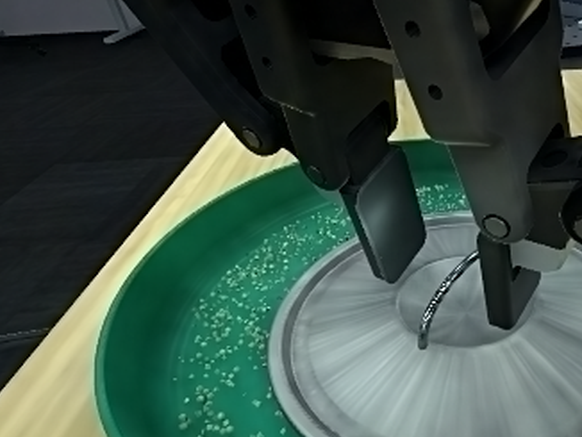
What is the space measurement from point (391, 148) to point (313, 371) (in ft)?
0.220

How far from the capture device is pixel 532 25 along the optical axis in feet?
0.256

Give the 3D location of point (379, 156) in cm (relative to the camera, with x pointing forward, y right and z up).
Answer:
(12.3, 2.4, 1.6)

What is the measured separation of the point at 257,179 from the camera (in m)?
0.215

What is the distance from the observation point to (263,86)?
0.100m

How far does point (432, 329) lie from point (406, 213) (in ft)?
0.118

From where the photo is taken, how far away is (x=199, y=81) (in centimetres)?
12.5

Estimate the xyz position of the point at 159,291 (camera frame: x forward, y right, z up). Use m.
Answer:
(0.177, -0.039, -0.026)

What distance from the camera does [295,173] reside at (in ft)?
0.727

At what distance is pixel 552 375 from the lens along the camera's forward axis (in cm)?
10.8

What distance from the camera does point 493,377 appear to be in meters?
0.112

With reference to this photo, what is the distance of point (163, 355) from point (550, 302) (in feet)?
0.396

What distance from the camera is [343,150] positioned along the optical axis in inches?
4.37

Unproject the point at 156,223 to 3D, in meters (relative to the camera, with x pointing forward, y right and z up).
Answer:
(0.249, -0.055, -0.005)

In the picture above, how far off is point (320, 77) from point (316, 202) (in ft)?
0.430

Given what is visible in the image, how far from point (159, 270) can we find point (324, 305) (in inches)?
2.20

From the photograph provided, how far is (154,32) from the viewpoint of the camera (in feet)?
0.403
